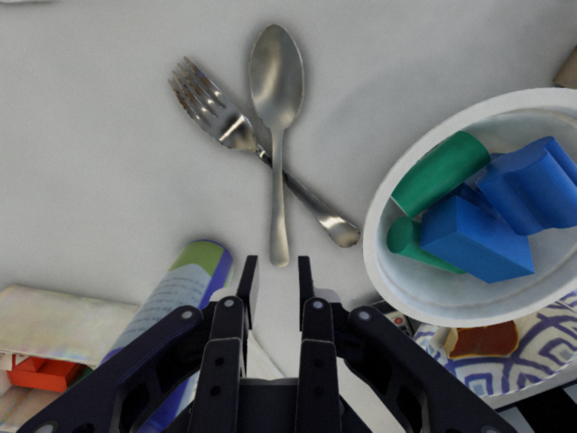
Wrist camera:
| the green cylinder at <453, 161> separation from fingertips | 13 cm. |
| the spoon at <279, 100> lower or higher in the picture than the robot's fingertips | Higher. |
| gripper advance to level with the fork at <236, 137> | 5 cm. |
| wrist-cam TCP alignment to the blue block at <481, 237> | Right: 12 cm; up: 2 cm. |
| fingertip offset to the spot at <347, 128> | Right: 5 cm; up: 8 cm; forward: 7 cm. |
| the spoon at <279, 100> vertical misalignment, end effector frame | Up: 10 cm. |
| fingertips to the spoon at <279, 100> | 11 cm. |
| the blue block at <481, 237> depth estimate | 15 cm. |
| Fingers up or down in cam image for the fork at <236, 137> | Up. |
